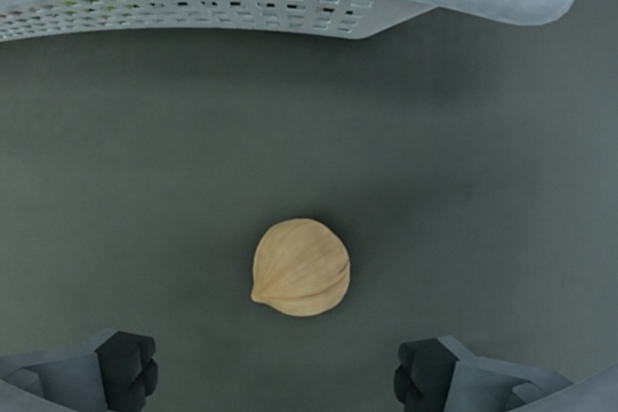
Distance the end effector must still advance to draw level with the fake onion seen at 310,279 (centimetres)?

3.5 centimetres

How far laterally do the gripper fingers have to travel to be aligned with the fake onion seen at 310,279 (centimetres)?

Right: 1.2 centimetres

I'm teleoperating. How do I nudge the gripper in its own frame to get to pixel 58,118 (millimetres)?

Left: 129 millimetres, then up: 88 millimetres, then forward: 77 millimetres

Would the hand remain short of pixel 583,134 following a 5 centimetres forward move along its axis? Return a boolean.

True

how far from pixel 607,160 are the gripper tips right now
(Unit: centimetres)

25.0 centimetres

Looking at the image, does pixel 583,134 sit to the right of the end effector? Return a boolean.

True

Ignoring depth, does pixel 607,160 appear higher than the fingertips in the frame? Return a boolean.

True

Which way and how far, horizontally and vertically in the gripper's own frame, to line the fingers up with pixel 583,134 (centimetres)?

Right: 20.2 centimetres, then up: 8.0 centimetres

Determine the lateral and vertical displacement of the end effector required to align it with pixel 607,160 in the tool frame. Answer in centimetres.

Right: 23.1 centimetres, then up: 6.3 centimetres

